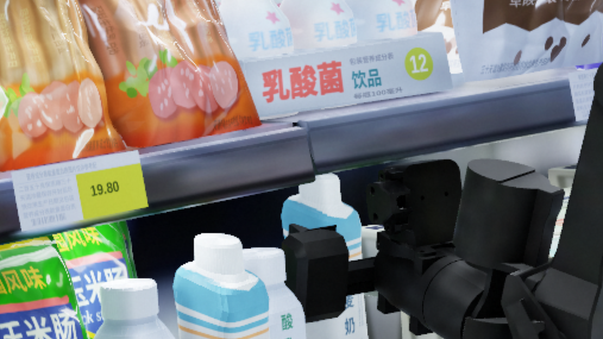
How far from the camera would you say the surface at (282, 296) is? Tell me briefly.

Looks like 162 centimeters.

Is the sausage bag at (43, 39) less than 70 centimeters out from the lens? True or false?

false

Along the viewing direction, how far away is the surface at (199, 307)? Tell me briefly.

It's 155 centimeters away.

